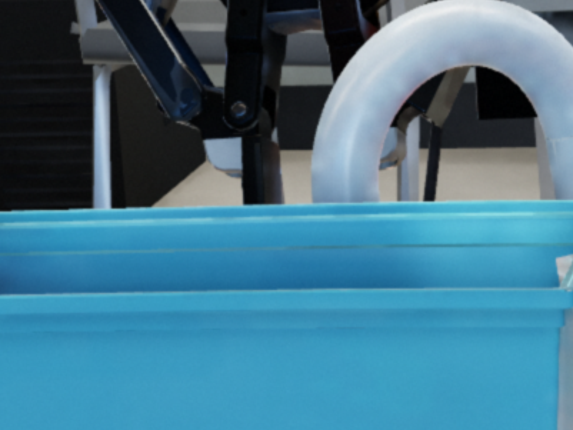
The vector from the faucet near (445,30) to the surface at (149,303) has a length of 0.15 meters.
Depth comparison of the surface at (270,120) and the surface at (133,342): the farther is the surface at (270,120).
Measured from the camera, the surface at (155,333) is 0.73 meters away.
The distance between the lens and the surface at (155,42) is 0.92 meters.
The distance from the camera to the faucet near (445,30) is 0.83 meters.
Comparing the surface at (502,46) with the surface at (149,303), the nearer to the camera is the surface at (149,303).
